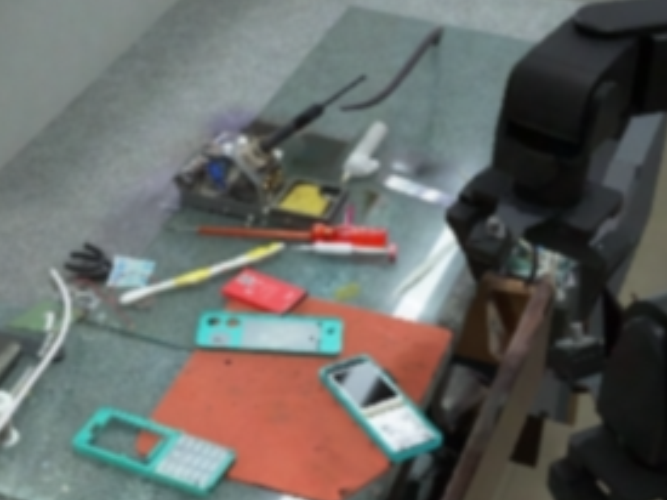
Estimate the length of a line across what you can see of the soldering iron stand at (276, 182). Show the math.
Real size ≈ 17.2 cm
Edge pixels: (184, 164), (349, 197)
Size in the image = √((349 − 184)² + (197 − 164)²) = 168 px
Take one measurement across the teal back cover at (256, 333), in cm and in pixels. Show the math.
Real size ≈ 12.8 cm
Edge pixels: (196, 330), (341, 338)
Size in the image = √((341 − 196)² + (338 − 330)²) = 145 px
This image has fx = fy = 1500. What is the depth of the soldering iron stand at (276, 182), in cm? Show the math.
Depth = focal length × real size / size in the image = 1500 × 17.2 / 168 = 153.6 cm
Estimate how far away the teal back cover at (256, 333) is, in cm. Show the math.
Depth = focal length × real size / size in the image = 1500 × 12.8 / 145 = 132.4 cm
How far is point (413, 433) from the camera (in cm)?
121.3
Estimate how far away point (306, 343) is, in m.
1.306
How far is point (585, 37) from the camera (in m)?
1.098
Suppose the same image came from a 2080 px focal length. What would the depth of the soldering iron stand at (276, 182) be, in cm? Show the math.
Depth = focal length × real size / size in the image = 2080 × 17.2 / 168 = 213.0 cm
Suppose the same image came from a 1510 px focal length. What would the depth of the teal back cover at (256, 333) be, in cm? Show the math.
Depth = focal length × real size / size in the image = 1510 × 12.8 / 145 = 133.3 cm
